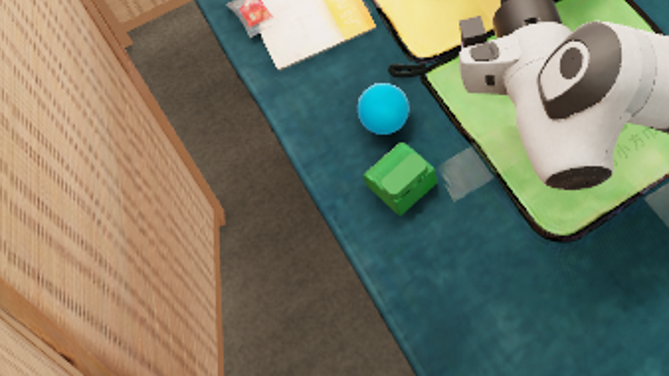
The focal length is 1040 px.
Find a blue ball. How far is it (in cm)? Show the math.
Position in the image: (386, 101)
Endpoints: (358, 108), (409, 108)
Span in pixels = 409 − 358 = 51 px
Actual span ≈ 6.3 cm
Depth = focal length × actual span ÷ span in pixels = 1040 × 6.3 ÷ 51 = 128.5 cm
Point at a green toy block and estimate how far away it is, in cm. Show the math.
Position in the image: (408, 181)
Endpoints: (382, 158), (421, 197)
Span in pixels = √((421 − 382)² + (197 − 158)²) = 55 px
Actual span ≈ 6.7 cm
Depth = focal length × actual span ÷ span in pixels = 1040 × 6.7 ÷ 55 = 126.7 cm
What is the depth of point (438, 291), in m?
1.19
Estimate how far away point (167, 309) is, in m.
1.61
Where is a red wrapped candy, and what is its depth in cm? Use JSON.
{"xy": [258, 22], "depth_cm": 141.7}
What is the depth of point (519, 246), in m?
1.21
